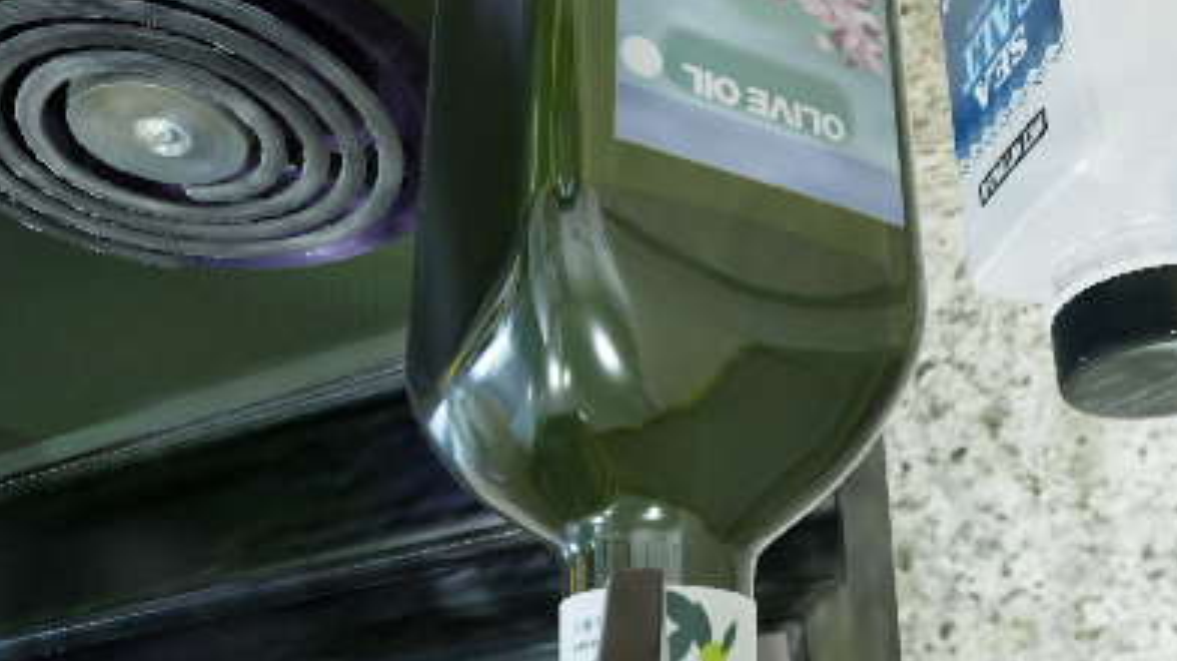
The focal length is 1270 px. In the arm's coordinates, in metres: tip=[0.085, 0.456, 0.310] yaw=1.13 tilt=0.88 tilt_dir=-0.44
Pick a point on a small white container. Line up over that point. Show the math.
Small white container: at (1070, 139)
Where the gripper would land: above the picture
Gap right in the picture ≈ 0.061 m
Gap up in the picture ≈ -0.099 m
Picture right, in the arm's axes = (cos(yaw), sin(yaw)) = (cos(1.13), sin(1.13)) = (0.427, 0.904)
Picture up, in the arm's axes = (-sin(yaw), cos(yaw)) = (-0.904, 0.427)
Move = gap right * picture right + gap up * picture up = 0.061 * (0.427, 0.904) + (-0.099) * (-0.904, 0.427) = (0.116, 0.013) m
Goal = tip + move = (0.085, 0.456) + (0.116, 0.013) = (0.201, 0.469) m
Length of the move = sqrt(0.116^2 + 0.013^2) = 0.117 m
Already lined up (within 0.02 m)? 0.117 >= 0.02, so no
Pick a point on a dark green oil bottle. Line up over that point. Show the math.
Dark green oil bottle: at (674, 184)
Where the gripper would land: above the picture
Gap right in the picture ≈ -0.034 m
Gap up in the picture ≈ 0.005 m (measured in the arm's xy plane; from this camera angle, the point appears below the landing spot)
Picture right, in the arm's axes = (cos(yaw), sin(yaw)) = (cos(1.13), sin(1.13)) = (0.427, 0.904)
Picture up, in the arm's axes = (-sin(yaw), cos(yaw)) = (-0.904, 0.427)
Move = gap right * picture right + gap up * picture up = -0.034 * (0.427, 0.904) + 0.005 * (-0.904, 0.427) = (-0.019, -0.029) m
Goal = tip + move = (0.085, 0.456) + (-0.019, -0.029) = (0.066, 0.427) m
Length of the move = sqrt((-0.019)^2 + (-0.029)^2) = 0.035 m
Already lined up (within 0.02 m)? 0.035 >= 0.02, so no
